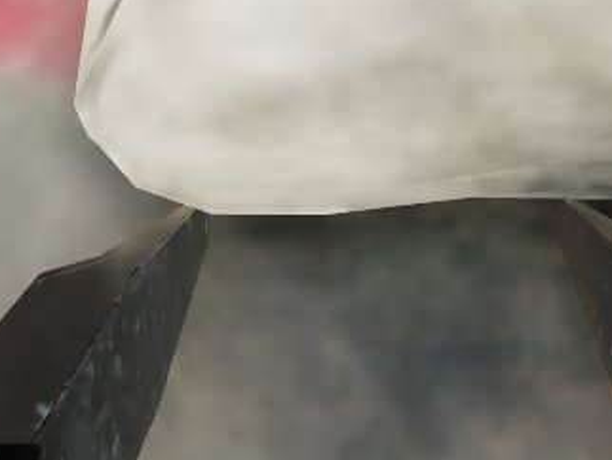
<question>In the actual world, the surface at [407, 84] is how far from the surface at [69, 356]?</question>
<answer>0.048m.</answer>
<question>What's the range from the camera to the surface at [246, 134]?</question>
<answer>0.086m.</answer>
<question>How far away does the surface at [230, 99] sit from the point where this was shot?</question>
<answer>0.087m.</answer>
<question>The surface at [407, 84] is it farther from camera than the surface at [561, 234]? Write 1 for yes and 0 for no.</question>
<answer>0</answer>
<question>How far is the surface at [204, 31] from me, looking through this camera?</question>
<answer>0.092m.</answer>
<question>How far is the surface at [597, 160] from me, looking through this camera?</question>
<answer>0.077m.</answer>
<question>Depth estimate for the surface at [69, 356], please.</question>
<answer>0.069m.</answer>
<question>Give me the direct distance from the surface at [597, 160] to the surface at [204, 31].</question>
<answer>0.056m.</answer>
